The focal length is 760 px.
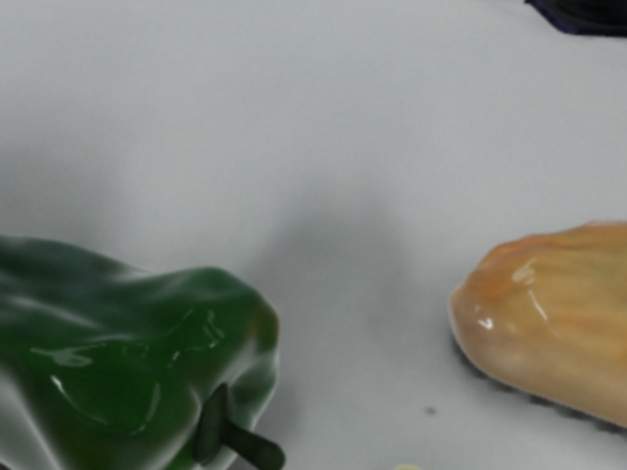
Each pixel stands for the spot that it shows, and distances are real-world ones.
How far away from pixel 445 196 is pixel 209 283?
17.7 centimetres

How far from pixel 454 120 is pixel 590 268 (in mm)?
162

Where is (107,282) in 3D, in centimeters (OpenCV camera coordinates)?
(-4.5, 1.0, 16.4)

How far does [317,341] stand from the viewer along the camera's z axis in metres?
0.24

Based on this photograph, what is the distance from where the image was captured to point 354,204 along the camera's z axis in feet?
1.01

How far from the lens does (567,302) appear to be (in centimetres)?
22.5

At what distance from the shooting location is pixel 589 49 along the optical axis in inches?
18.96

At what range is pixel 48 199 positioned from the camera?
0.935ft

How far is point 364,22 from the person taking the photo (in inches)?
18.84

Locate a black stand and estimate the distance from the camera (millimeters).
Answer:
(617,14), 506 millimeters

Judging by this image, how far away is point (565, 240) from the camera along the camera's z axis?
0.802 feet

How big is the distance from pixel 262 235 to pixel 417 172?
0.09m

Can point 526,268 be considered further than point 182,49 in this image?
No

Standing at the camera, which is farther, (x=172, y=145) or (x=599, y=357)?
(x=172, y=145)

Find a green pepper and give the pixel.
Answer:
(41, 378)

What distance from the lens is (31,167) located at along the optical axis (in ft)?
0.99

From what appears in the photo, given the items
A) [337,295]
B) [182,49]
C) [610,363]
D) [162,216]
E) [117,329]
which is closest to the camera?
[117,329]

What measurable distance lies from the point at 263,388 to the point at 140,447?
5.1 cm

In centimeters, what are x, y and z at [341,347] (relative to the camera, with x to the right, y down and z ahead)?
(0.9, 3.5, 23.8)
